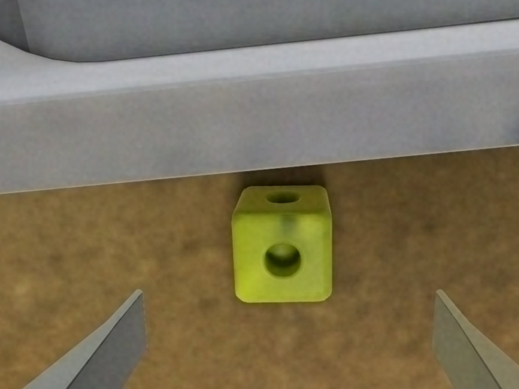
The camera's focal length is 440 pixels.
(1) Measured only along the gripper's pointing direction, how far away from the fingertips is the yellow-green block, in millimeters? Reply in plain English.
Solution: Projected onto the approach axis, the distance from the fingertips to the yellow-green block comes to 25 mm.
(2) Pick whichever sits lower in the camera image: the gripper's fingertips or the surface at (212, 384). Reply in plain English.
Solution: The surface at (212, 384) is lower in the camera image.
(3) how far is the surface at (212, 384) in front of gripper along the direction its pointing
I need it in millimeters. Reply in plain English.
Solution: Depth-wise, along the approach, the surface at (212, 384) lies in front of the fingers by 59 mm.
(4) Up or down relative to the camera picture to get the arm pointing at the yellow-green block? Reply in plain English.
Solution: In image space, the end effector points at the yellow-green block after moving up.
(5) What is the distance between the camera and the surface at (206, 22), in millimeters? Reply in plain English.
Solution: The camera depth at the surface at (206, 22) is 157 mm.
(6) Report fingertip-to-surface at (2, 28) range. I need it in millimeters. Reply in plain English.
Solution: The separation between the fingertips and the surface at (2, 28) measures 143 mm.
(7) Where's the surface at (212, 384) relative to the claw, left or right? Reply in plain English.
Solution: The surface at (212, 384) is positioned to the gripper's left.
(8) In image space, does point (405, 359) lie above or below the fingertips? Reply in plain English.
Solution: In the photo, point (405, 359) is below the fingertips.
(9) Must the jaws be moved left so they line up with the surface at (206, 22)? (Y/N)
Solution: Y
